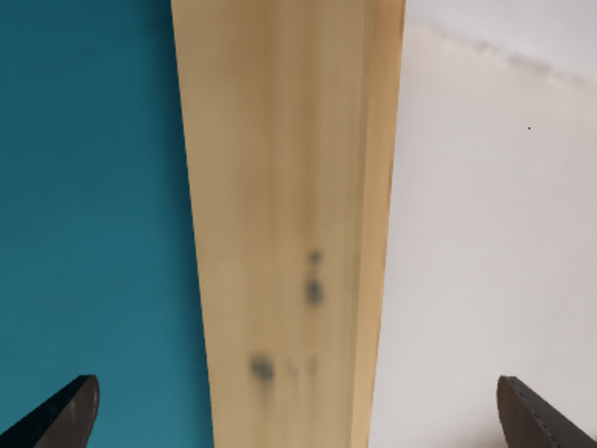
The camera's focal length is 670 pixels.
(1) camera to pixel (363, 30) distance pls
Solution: 0.109 m
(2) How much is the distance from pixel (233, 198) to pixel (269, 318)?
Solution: 0.029 m
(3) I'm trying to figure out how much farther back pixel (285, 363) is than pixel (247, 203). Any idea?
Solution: 0.021 m
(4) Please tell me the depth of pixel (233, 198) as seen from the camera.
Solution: 0.122 m
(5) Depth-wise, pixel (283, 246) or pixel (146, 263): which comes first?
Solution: pixel (283, 246)
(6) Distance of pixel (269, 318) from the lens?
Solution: 0.136 m
